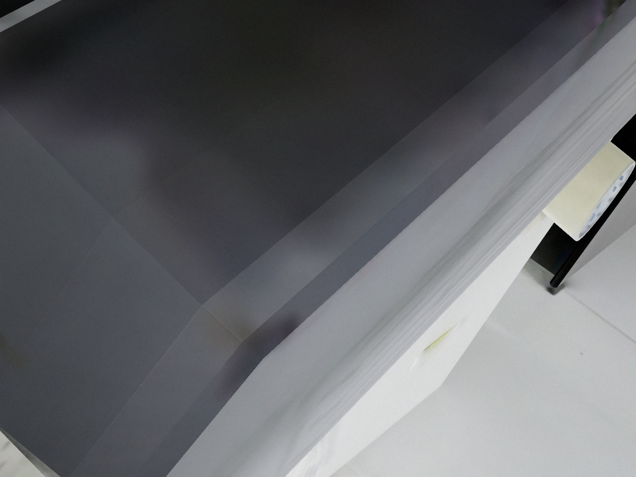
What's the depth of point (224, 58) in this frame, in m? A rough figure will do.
0.06 m

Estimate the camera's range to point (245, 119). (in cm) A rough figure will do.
6 cm

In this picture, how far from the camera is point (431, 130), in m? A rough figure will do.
0.06 m

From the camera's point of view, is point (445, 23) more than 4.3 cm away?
yep

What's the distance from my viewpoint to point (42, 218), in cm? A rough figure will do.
5 cm

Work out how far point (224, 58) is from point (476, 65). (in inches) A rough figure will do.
1 in

